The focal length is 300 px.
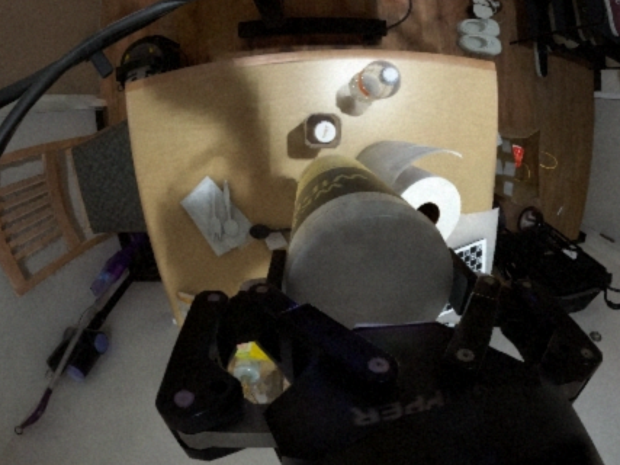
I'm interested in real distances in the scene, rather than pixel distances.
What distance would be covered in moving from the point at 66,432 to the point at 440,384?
45.66 inches

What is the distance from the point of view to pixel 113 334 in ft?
3.53

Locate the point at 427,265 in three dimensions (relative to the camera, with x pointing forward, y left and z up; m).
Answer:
(0.128, -0.054, -0.015)

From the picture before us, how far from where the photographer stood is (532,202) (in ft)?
4.78

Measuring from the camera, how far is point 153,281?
1.53 meters

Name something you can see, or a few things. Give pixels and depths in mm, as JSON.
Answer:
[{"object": "clear bottle", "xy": [366, 83], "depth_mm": 419}, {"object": "shoe rack", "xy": [533, 13], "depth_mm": 895}, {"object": "white paper napkin", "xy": [202, 208], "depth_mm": 655}]

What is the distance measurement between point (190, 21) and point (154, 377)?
61.19 inches

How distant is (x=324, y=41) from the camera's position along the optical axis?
115.7 cm

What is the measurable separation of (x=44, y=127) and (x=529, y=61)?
2.44m

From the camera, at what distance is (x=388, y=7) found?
108.5cm

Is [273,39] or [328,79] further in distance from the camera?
[273,39]

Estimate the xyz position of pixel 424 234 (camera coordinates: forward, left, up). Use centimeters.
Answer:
(12.2, -5.0, -0.1)

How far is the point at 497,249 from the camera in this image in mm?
1268

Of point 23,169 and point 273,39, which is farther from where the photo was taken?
point 273,39

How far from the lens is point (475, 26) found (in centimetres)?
107.4

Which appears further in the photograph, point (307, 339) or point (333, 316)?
point (333, 316)

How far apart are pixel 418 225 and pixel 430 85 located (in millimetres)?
587

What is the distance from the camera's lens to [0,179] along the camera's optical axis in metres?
0.62
